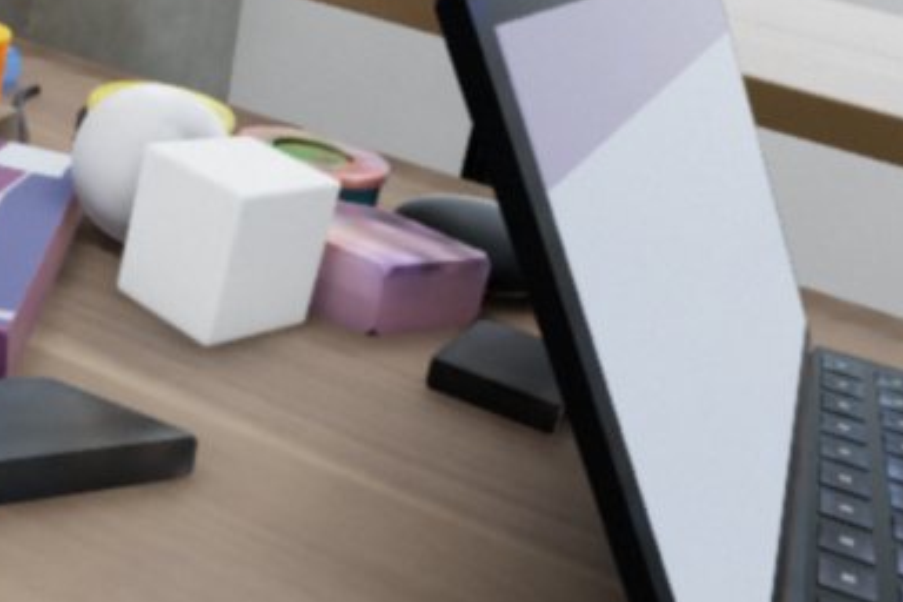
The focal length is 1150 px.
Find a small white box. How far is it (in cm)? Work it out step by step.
Location: (224, 217)
Opposite edges: (131, 217), (319, 264)
Apparent size = √((319 − 131)² + (264 − 217)²) = 194 px
Actual size ≈ 7.1 cm
Distance from the camera = focal length × actual size / apparent size = 1150 × 7.1 / 194 = 42.1 cm
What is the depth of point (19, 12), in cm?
180.0
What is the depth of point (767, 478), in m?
0.314
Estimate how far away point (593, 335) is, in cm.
19.2
